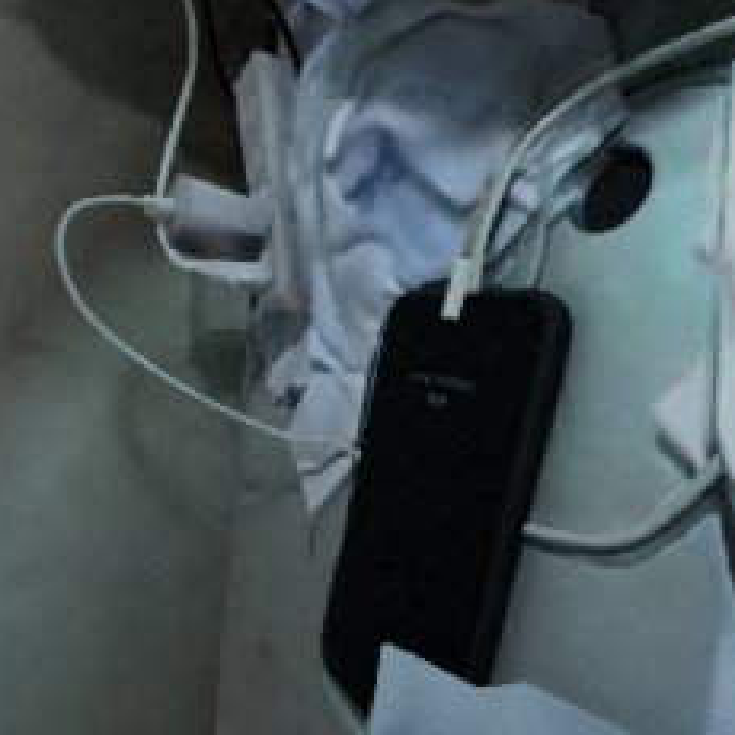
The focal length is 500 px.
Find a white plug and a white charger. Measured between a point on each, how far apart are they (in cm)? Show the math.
White plug: at (215, 270), depth: about 24.1 cm
White charger: at (212, 218), depth: about 23.8 cm
Difference across the image: about 2.3 cm
Depth difference = 24.1 - 23.8 = 0.3 cm
Total distance = sqrt(difference across the image^2 + depth difference^2) = sqrt(2.3^2 + 0.3^2) = 2.3 cm
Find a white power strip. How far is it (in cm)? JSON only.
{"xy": [266, 161], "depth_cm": 25.0}
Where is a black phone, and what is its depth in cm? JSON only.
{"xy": [426, 477], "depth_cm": 17.7}
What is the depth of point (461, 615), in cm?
15.8
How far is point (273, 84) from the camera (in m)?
0.262
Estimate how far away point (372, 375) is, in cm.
21.6
